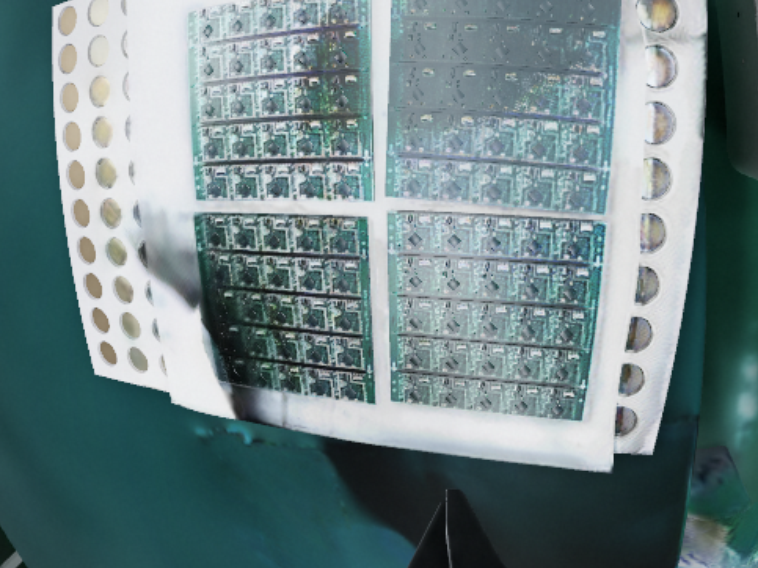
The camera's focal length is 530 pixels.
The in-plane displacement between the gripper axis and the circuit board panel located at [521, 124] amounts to 3 centimetres right and 7 centimetres up.
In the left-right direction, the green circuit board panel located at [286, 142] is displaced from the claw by 9 centimetres left.
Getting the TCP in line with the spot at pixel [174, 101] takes 17 centimetres left and 9 centimetres up.
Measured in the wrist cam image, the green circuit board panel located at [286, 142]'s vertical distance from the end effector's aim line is 6 centimetres up.
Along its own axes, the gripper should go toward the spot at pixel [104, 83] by 23 centimetres left and 11 centimetres up.
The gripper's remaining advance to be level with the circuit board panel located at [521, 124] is 18 centimetres.
